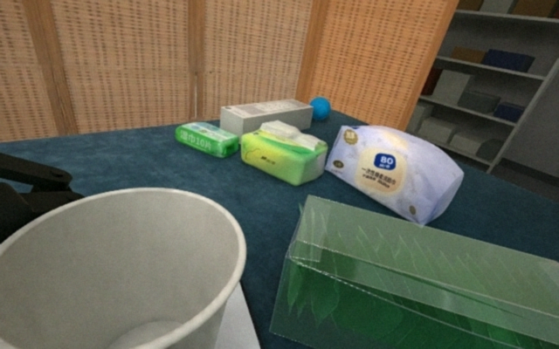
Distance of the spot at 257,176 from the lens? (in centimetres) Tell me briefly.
Close to 47.6 cm.
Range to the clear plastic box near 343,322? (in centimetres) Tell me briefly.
20.7 cm.
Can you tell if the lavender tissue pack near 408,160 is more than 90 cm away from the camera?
no
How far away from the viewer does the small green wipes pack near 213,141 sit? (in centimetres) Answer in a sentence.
I'd estimate 50.4 cm.
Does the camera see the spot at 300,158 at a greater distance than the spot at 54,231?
yes
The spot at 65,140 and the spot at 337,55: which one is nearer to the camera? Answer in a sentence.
The nearer one is the spot at 65,140.
